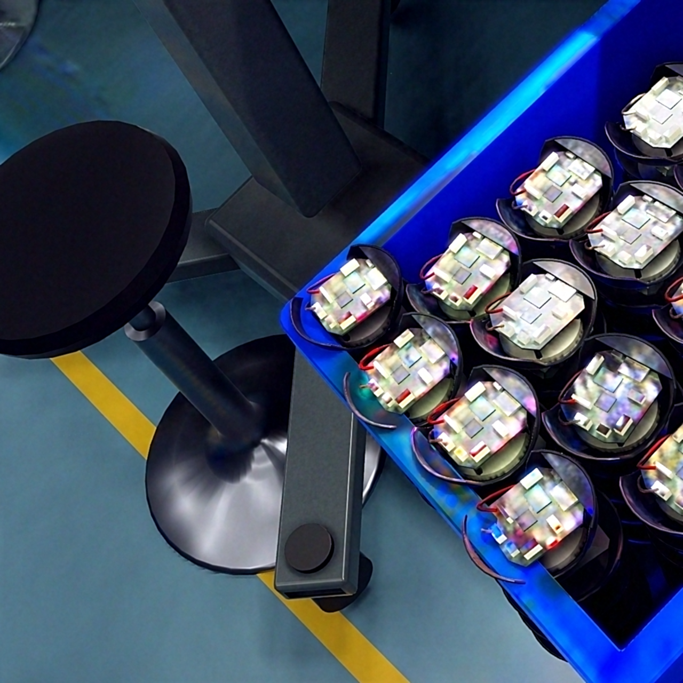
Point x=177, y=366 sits 1.5 metres from the camera.
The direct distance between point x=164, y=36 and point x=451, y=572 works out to 0.7 metres.
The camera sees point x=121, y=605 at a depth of 1.6 metres.
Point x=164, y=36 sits 1.4 metres from the camera.
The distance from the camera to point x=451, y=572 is 1.5 metres.
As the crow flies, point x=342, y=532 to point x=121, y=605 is 0.4 metres.
